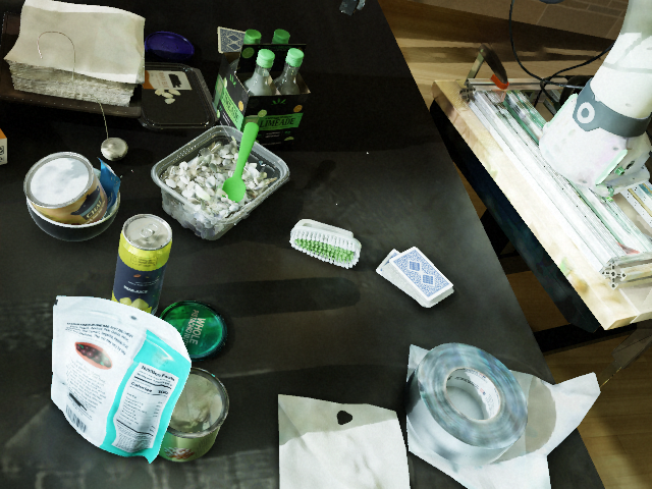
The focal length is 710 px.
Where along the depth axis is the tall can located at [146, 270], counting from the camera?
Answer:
80.7 centimeters
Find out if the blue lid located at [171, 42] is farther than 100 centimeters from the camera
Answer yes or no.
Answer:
yes
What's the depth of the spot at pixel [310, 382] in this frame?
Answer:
90.5 centimeters
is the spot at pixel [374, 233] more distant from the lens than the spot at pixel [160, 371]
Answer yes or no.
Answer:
yes
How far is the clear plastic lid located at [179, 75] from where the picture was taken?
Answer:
124.1 centimeters
